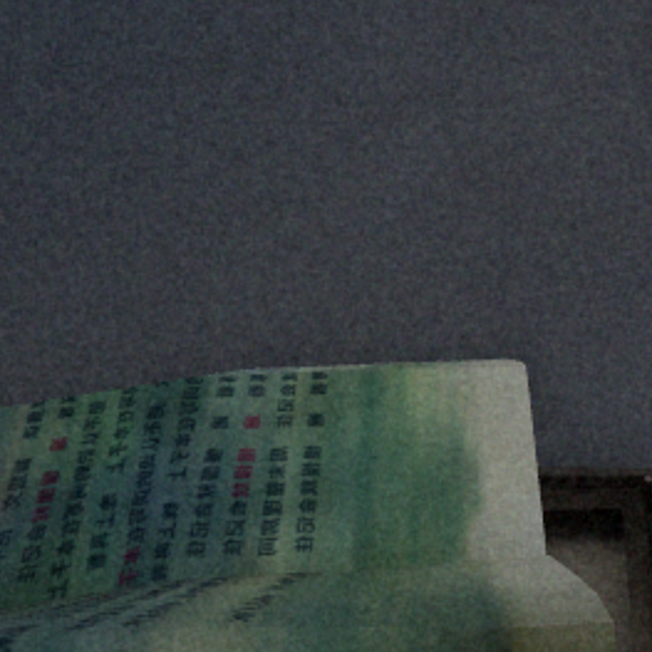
The z-distance from the camera to the surface at (x=288, y=410) is 153 mm.
The z-distance from the camera to the surface at (x=78, y=211) is 251 mm.
The z-distance from the camera to the surface at (x=613, y=162) is 209 mm.
The z-distance from the camera to the surface at (x=78, y=26) is 292 mm.
The z-distance from the camera to the surface at (x=601, y=110) is 220 mm.
The z-distance from the camera to the surface at (x=43, y=350) is 228 mm.
